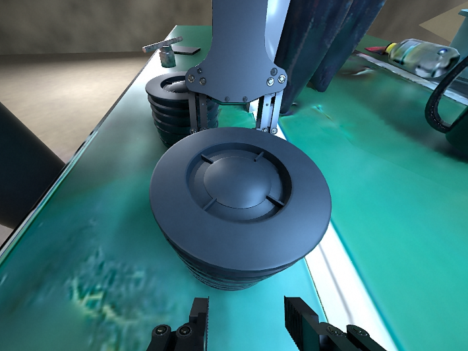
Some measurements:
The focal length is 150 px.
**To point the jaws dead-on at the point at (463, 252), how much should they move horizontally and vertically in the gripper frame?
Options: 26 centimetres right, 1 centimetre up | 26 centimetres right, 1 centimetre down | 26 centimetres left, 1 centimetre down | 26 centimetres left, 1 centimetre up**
26 centimetres right, 1 centimetre up

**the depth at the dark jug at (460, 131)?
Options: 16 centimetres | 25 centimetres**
25 centimetres

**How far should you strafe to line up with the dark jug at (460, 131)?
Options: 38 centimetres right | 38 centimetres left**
38 centimetres right

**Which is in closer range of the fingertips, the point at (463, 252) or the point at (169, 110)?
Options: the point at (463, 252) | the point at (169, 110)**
the point at (169, 110)

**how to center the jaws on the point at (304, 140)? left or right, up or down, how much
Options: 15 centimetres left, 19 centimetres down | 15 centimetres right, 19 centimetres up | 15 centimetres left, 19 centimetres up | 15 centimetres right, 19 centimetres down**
15 centimetres right, 19 centimetres up

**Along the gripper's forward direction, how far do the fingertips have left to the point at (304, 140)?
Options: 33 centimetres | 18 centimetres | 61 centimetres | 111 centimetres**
18 centimetres

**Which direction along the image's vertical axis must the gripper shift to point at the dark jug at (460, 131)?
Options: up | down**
up

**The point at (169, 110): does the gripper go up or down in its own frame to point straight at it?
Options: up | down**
up

